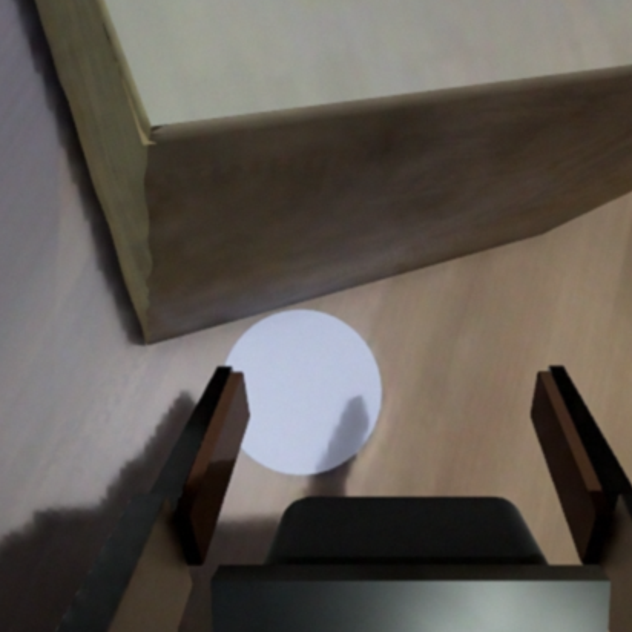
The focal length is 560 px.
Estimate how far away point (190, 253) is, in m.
0.12
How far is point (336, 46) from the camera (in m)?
0.07
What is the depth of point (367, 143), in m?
0.09
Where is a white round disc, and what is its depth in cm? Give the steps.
Position in the image: (318, 388)
Edge pixels: (289, 310), (322, 472)
Apparent size = √((322 − 289)² + (472 − 310)²) = 165 px
Real size ≈ 7.7 cm
Depth = focal length × real size / apparent size = 560 × 7.7 / 165 = 26.1 cm
